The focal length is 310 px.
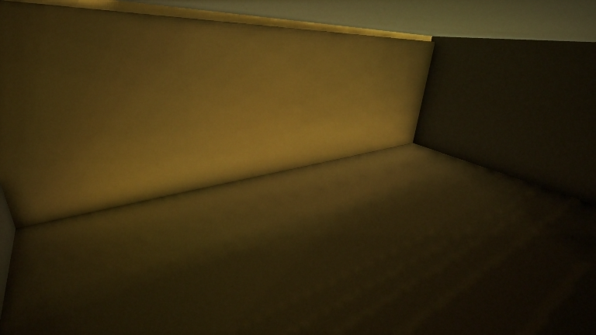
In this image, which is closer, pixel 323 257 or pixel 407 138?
pixel 323 257

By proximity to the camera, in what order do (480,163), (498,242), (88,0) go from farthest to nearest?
1. (480,163)
2. (498,242)
3. (88,0)

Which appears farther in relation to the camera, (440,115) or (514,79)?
(440,115)

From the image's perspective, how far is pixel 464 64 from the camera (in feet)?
0.819

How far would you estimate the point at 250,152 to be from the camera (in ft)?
0.639

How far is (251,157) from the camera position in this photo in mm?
197

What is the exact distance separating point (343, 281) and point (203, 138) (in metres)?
0.107

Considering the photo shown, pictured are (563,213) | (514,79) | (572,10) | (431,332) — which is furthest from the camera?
(514,79)

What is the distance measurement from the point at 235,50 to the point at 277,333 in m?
0.137

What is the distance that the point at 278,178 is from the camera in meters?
0.204

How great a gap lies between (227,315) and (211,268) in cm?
2.4

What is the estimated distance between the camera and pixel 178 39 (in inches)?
5.84

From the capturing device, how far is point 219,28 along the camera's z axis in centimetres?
15.7

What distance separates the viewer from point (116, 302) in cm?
10.4

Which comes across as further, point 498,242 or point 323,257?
point 498,242

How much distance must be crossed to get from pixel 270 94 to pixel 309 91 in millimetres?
30

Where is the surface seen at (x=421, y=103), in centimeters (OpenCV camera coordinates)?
(11.3, -5.9, 28.6)

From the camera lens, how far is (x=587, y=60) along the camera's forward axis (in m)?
0.191

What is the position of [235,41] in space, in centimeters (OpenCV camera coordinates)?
(-3.3, -6.7, 16.5)

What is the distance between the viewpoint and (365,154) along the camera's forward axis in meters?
0.259

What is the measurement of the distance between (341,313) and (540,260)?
10.2 cm

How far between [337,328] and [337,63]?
166 millimetres

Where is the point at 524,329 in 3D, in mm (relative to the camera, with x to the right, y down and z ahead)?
(77, 55, 106)
